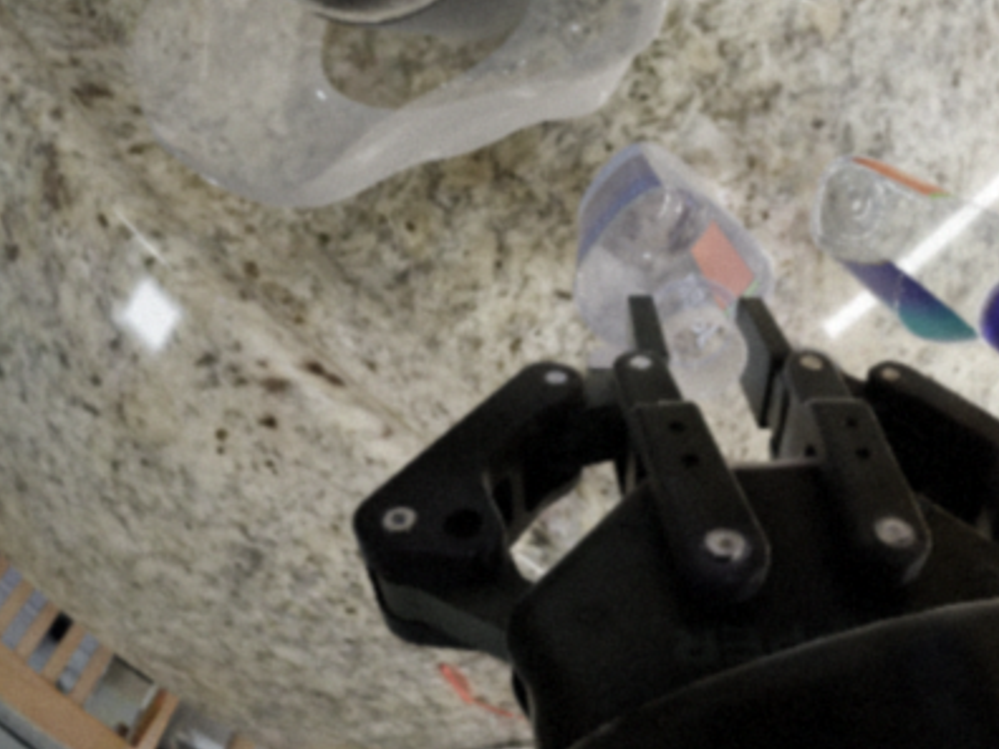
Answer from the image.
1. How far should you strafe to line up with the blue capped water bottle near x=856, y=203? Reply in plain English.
103 mm right or so.
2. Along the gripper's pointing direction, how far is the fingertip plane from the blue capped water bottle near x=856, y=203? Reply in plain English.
113 mm ahead.
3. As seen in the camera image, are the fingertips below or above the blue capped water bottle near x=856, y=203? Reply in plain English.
The fingertips appear below the blue capped water bottle near x=856, y=203 in the camera image.
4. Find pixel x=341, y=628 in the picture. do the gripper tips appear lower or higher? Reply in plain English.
In the picture, the gripper tips appear higher than pixel x=341, y=628.
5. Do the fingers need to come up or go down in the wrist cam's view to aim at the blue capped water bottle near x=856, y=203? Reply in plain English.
That's a move up.
